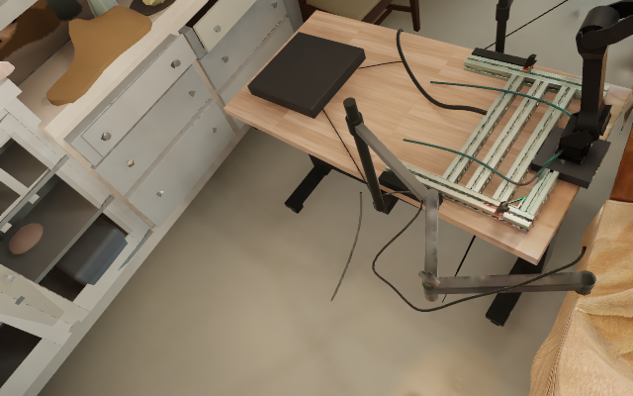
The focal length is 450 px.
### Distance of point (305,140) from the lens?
It's roughly 4.9 ft from the lens.

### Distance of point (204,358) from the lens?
It's roughly 6.3 ft from the lens.

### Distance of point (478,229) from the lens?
It's roughly 3.8 ft from the lens.

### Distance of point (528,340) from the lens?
It's roughly 5.3 ft from the lens.

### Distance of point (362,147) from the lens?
It's roughly 3.6 ft from the lens.

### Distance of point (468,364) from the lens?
It's roughly 5.3 ft from the lens.

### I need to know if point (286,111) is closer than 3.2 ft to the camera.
no

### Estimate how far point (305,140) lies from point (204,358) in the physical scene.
Close to 3.5 ft.

